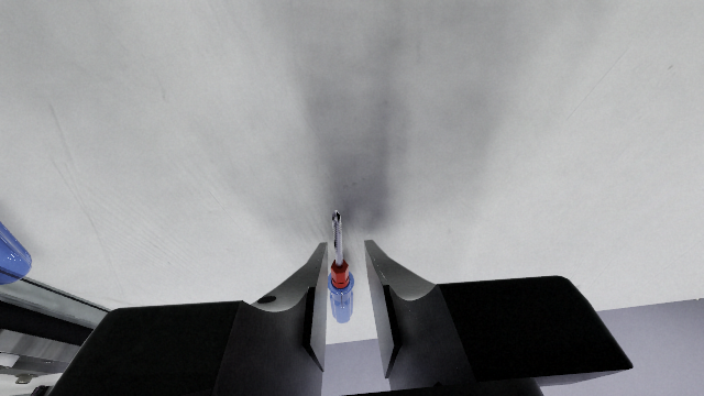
Q1. How big is the gap between the gripper tips and the spot at pixel column 106, row 128?
A1. 12 centimetres

Q2. From the jaws, how far left or right is the spot at pixel column 233, row 218?
A2. left: 6 centimetres

Q3. What lateral offset separates the spot at pixel column 100, row 240 from the gripper's fingertips?
A3. left: 15 centimetres

